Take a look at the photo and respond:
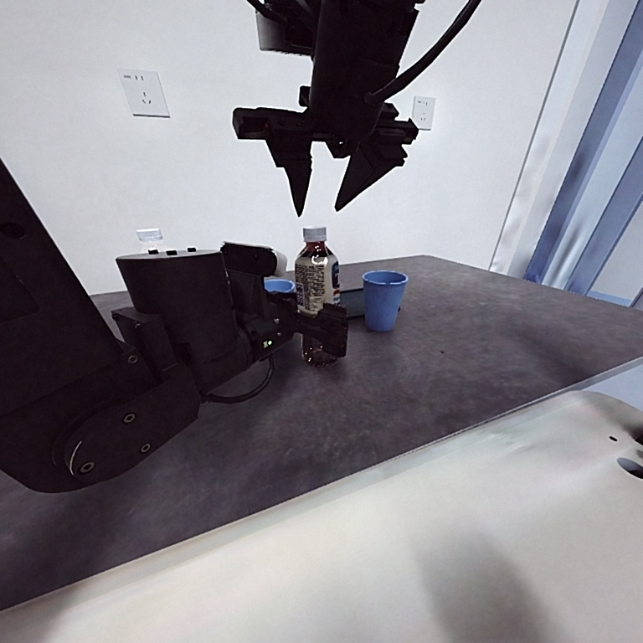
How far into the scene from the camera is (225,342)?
0.530ft

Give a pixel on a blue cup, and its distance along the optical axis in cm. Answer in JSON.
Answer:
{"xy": [385, 293], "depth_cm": 37.6}

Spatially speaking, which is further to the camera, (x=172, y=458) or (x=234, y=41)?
(x=234, y=41)

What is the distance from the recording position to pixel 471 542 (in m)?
0.159

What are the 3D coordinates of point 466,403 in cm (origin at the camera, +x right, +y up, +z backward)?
(18.9, -10.7, -27.3)

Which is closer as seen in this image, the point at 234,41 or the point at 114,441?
the point at 114,441

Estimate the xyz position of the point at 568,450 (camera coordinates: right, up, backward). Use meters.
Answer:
(0.253, -0.132, -0.215)

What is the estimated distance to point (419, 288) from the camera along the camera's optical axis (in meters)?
0.637

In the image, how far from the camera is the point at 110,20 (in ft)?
1.604

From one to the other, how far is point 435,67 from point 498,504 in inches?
46.33

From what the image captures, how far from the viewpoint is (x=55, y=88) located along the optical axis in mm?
506

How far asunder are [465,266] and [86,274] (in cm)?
132.6

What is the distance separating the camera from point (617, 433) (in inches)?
8.99

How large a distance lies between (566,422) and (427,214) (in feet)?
3.085

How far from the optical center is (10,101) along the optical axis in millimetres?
496

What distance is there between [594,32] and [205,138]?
153.8 cm

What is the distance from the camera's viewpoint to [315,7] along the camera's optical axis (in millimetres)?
143
